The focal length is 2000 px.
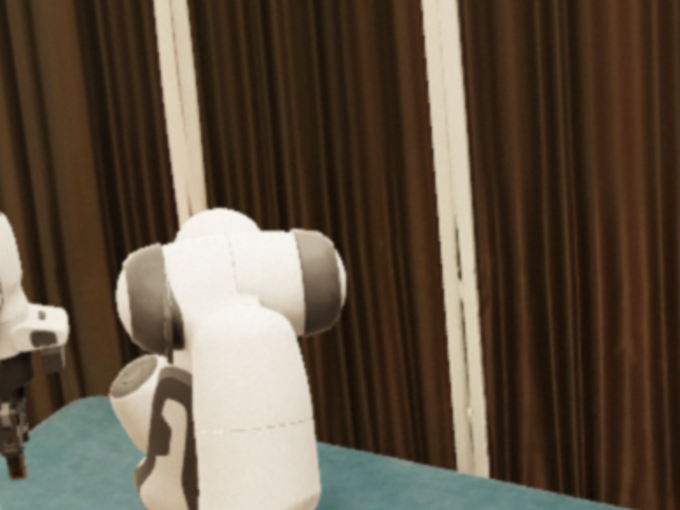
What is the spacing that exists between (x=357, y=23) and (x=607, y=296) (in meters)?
0.533

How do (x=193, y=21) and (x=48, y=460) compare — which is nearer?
(x=48, y=460)

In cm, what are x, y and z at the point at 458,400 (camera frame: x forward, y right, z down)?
(307.2, 18.2, 22.4)

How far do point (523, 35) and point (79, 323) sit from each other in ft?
3.011

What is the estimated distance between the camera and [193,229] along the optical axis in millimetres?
1987

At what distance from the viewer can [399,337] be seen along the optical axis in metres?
3.098

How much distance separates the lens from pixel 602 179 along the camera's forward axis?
282.4 centimetres

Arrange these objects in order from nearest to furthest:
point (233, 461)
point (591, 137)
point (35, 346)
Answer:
point (233, 461)
point (35, 346)
point (591, 137)

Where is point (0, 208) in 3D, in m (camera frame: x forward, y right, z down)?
(3.119, -0.532, -0.073)

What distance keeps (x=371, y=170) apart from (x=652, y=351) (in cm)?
49.2

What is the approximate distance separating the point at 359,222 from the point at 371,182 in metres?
0.077

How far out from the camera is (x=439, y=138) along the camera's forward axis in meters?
2.893

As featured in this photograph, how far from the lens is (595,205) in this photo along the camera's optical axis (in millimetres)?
2845

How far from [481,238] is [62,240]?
0.691 m

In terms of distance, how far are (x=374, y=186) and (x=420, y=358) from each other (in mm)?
287

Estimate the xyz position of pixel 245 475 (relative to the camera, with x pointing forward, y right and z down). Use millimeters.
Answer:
(1789, -85, 199)

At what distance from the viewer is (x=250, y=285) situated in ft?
6.135

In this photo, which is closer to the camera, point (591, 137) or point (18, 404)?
point (18, 404)

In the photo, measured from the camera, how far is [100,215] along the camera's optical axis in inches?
125.46

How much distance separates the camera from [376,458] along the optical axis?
2.796m

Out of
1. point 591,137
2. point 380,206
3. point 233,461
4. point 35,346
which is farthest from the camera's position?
point 380,206

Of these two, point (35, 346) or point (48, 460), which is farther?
point (48, 460)

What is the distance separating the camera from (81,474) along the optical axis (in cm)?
283.4
